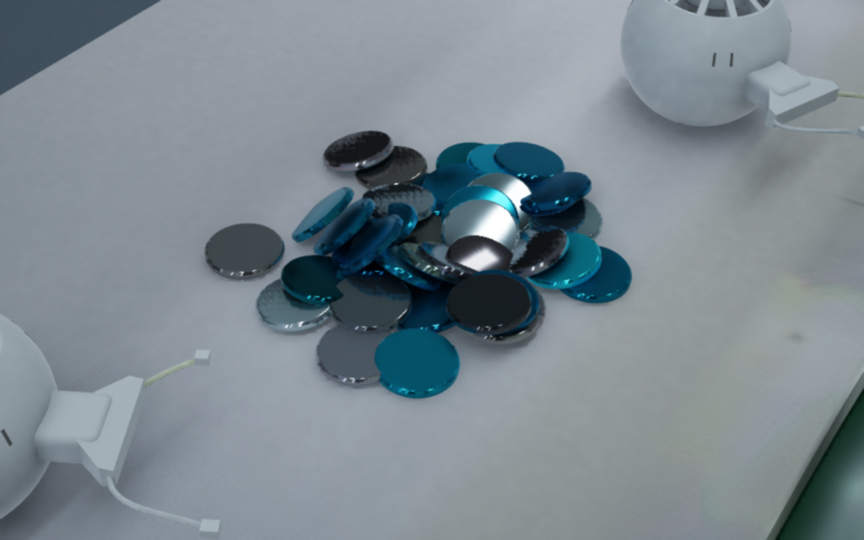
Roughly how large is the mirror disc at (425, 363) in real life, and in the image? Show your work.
Real span ~ 2.6 cm
Edge pixels: (375, 363), (459, 363)
Apparent span = 459 - 375 = 84 px
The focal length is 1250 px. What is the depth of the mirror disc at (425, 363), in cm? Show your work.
Depth = focal length * real span / apparent span = 1250 * 2.6 / 84 = 38.7 cm
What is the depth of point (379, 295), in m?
0.411
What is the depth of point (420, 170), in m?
0.465
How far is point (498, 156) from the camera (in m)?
0.466
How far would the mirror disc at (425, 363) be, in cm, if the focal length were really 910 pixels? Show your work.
Depth = focal length * real span / apparent span = 910 * 2.6 / 84 = 28.2 cm
